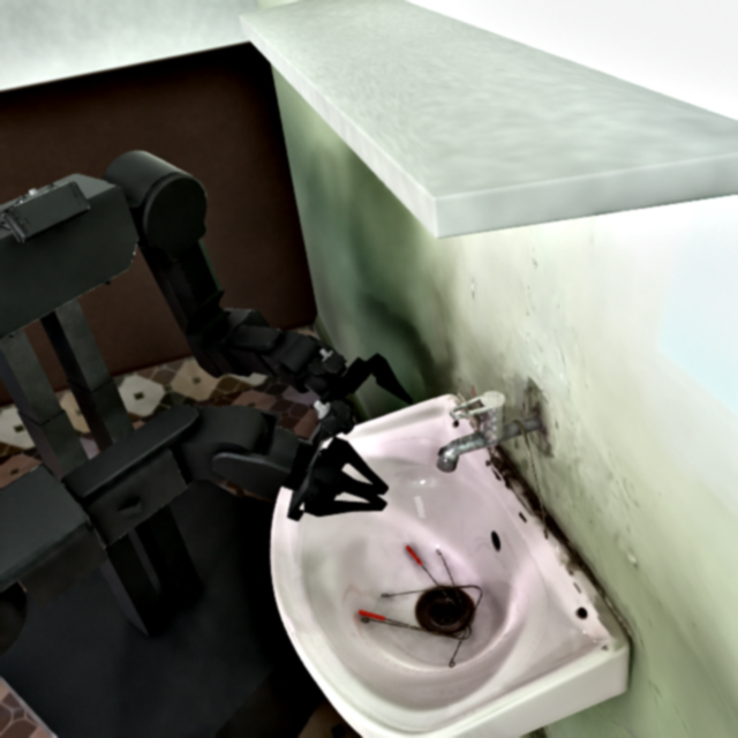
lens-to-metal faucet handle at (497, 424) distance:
0.709 m
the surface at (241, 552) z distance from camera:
1.610 m
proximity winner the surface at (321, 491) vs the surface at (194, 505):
the surface at (321, 491)
